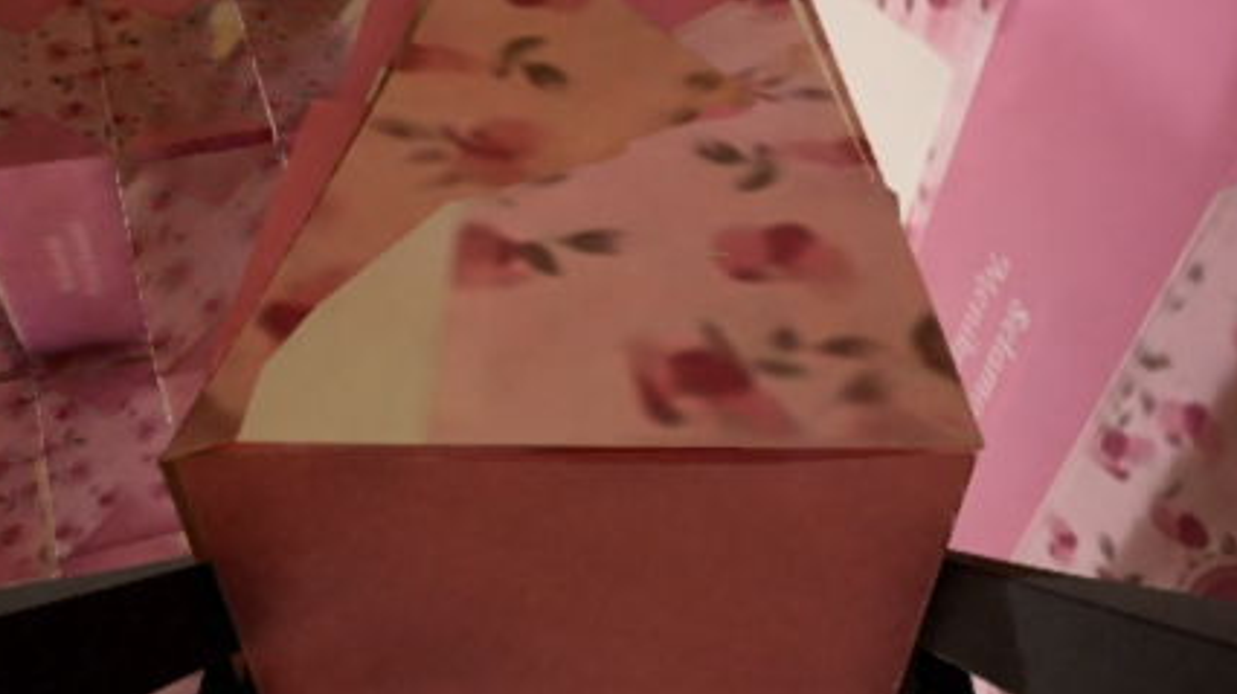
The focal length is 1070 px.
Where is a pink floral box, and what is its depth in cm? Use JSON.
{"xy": [709, 378], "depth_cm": 9.8}
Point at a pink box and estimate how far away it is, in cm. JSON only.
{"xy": [15, 74], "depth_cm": 50.5}
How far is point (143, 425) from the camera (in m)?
0.578
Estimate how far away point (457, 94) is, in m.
0.133
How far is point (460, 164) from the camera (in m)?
0.124
